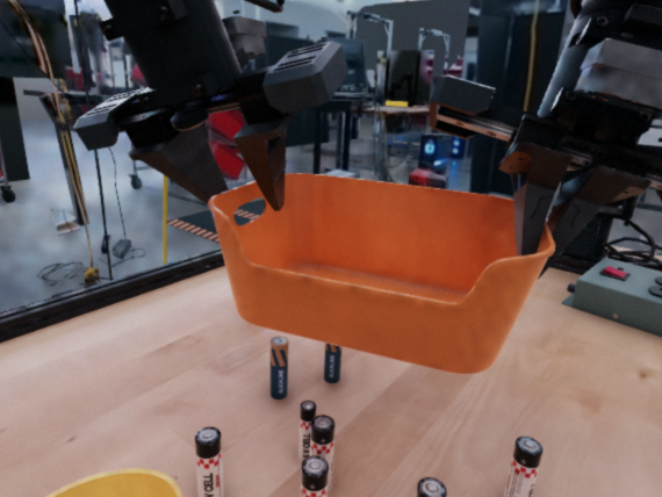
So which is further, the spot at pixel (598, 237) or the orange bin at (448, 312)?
spot at pixel (598, 237)
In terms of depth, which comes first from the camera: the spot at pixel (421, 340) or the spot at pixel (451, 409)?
spot at pixel (421, 340)
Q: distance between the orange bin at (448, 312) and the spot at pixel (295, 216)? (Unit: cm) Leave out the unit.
18.5
